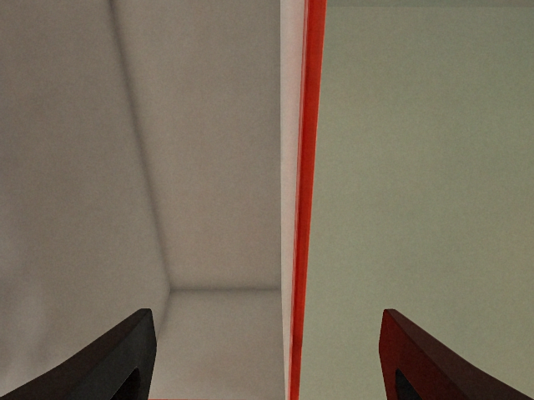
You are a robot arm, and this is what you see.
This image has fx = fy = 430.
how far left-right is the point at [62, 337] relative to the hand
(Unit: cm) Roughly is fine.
Left by 10 centimetres
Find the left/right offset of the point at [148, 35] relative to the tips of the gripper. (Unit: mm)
Left by 81 millimetres
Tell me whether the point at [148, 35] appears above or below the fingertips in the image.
Above
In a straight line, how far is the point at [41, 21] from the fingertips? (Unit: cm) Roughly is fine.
Approximately 17 centimetres
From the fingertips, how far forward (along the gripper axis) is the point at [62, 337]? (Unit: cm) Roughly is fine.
Approximately 7 centimetres
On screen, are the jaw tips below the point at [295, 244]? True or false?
True
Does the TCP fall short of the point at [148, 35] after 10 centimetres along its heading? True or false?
True
